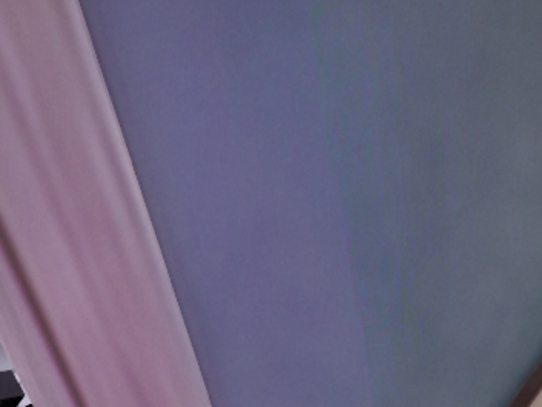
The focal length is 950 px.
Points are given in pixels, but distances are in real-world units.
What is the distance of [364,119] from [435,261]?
0.199ft

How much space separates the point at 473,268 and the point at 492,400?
6.4cm

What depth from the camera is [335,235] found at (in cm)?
19.6

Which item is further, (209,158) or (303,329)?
(303,329)

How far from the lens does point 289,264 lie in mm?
186

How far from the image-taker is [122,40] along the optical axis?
0.13 m

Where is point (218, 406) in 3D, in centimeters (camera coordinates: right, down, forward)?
(-1.0, 3.9, 18.3)

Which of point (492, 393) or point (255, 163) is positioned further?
point (492, 393)

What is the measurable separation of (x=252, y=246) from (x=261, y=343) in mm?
24

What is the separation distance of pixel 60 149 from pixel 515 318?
0.664 feet

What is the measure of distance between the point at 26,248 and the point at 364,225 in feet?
0.31

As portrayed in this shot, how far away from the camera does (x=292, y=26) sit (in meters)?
0.16

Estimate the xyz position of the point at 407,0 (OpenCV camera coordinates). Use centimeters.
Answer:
(2.7, -4.0, 18.8)

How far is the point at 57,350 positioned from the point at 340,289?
0.08 meters

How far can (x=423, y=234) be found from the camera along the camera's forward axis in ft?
0.75

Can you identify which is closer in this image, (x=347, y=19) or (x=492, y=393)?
(x=347, y=19)

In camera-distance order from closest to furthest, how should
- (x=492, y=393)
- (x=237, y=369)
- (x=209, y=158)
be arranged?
(x=209, y=158), (x=237, y=369), (x=492, y=393)

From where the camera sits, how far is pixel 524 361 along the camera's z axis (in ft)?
1.03

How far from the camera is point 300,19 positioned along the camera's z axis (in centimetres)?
16.3

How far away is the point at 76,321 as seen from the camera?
13.7cm

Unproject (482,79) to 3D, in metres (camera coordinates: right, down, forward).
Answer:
(0.049, -0.029, 0.225)

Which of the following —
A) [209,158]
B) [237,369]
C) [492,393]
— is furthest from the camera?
[492,393]

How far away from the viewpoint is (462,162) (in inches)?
9.11
